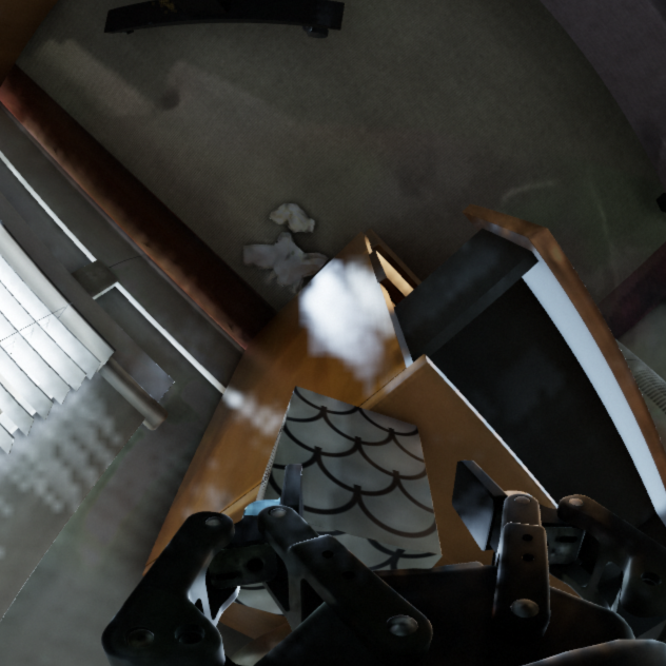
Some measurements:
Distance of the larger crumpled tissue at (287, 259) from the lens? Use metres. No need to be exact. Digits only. 1.05
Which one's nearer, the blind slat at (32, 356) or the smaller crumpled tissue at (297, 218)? blind slat
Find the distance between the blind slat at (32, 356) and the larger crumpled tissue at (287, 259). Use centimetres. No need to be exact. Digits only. 69
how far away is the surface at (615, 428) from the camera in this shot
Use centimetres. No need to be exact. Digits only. 56
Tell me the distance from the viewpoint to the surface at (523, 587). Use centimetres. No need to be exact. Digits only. 7
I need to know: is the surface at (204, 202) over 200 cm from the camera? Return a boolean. false
